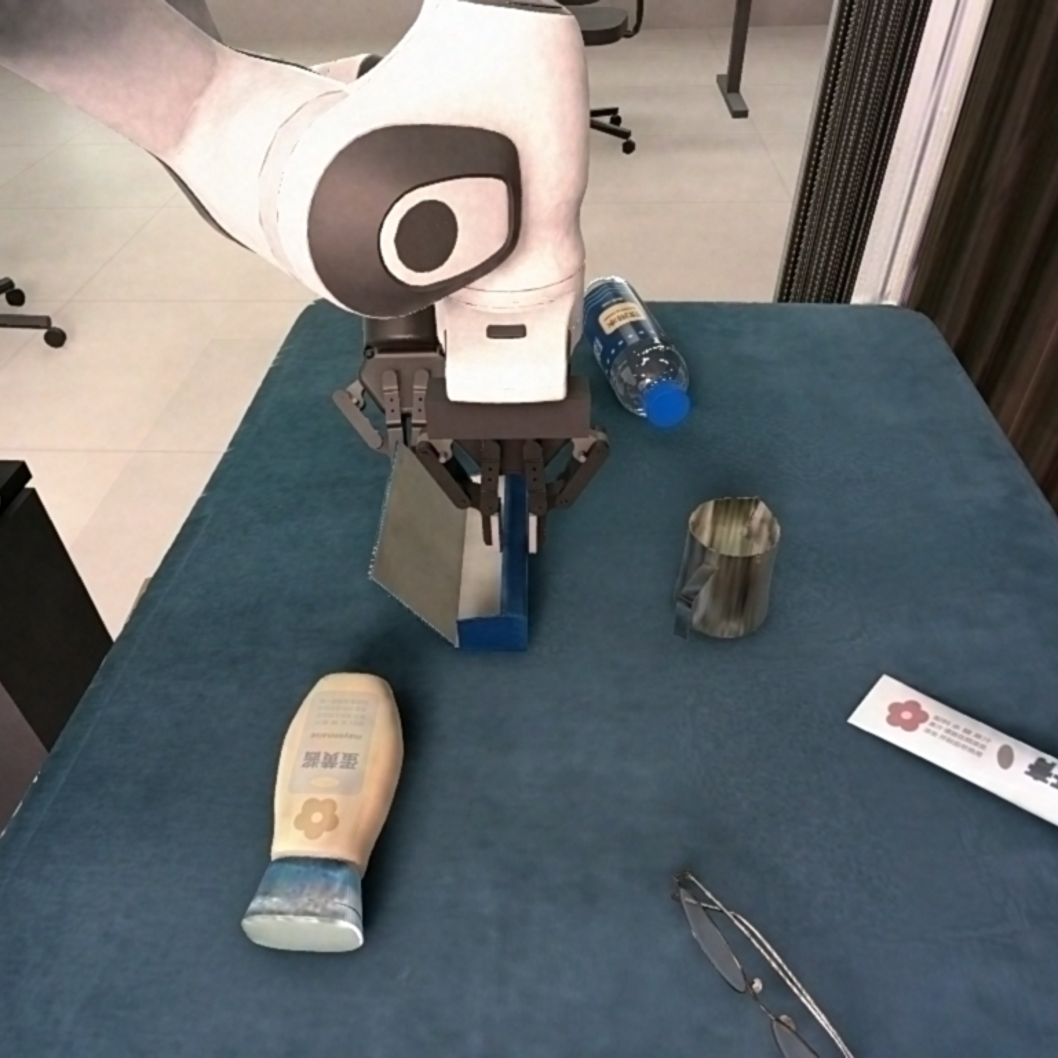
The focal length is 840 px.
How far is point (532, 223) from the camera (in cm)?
42.8
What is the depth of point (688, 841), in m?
0.483
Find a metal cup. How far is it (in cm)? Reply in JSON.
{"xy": [723, 573], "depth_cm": 55.7}
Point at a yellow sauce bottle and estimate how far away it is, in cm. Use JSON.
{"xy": [349, 754], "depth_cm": 48.2}
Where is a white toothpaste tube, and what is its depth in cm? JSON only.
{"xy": [945, 741], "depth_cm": 51.1}
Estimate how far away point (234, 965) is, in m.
0.440
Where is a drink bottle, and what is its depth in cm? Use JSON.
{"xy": [627, 368], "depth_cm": 76.8}
